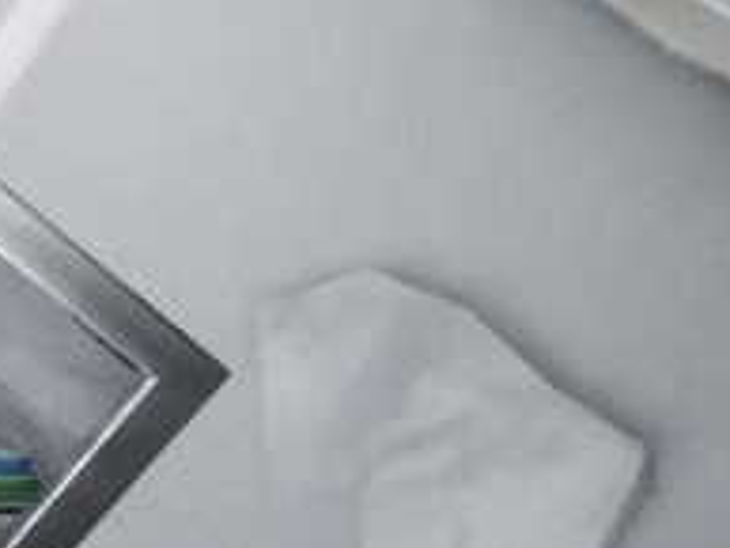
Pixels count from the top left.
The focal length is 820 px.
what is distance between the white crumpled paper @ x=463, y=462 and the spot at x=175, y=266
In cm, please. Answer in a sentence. They're about 10.4 centimeters apart.
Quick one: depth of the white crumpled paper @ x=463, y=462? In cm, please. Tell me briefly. About 24.7 centimeters from the camera.
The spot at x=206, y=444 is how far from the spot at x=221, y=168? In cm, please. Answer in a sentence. They're about 8.7 centimeters apart.
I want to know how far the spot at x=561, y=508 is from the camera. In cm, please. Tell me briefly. Somewhere near 24.6 centimeters.
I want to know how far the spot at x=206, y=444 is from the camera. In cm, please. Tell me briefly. 25.3 centimeters or so.
